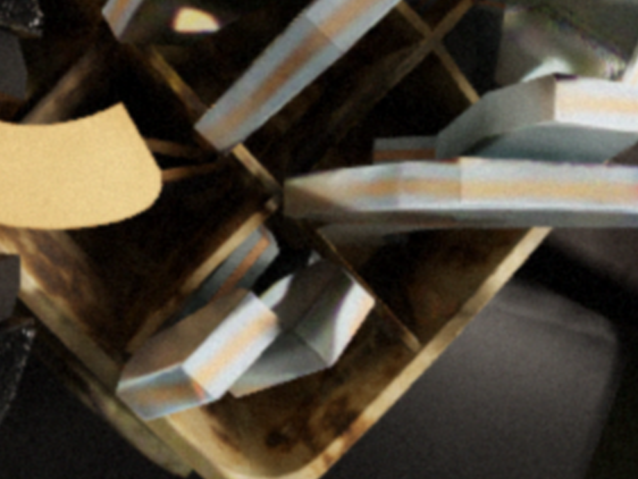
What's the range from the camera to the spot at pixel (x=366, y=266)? Close to 33.1 cm.
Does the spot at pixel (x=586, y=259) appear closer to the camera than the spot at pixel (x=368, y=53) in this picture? No.
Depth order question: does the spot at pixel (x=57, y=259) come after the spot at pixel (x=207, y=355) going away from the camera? Yes.
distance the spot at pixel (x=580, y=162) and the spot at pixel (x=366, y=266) Around 15.3 cm, point to point.
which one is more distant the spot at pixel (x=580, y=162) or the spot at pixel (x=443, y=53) It's the spot at pixel (x=443, y=53).
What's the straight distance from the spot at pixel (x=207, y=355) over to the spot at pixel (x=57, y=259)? It's about 11.3 cm.
